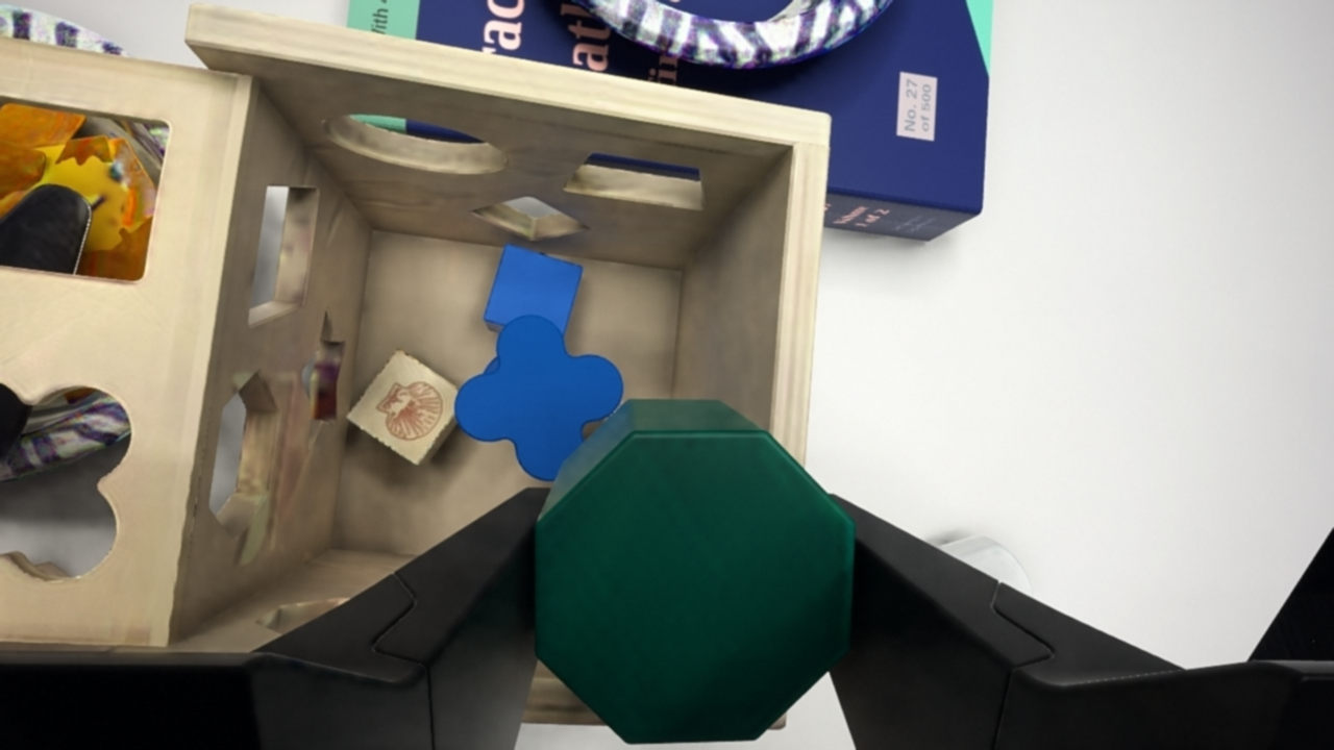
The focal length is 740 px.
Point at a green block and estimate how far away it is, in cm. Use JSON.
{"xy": [703, 505], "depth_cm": 8.6}
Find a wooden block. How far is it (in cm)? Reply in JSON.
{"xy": [419, 422], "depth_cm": 25.5}
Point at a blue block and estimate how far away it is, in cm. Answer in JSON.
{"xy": [533, 388], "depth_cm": 19.4}
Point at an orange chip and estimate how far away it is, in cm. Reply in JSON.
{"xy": [78, 153], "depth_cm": 25.1}
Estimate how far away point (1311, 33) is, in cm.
37.6
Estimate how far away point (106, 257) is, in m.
0.252
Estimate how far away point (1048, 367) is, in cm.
33.6
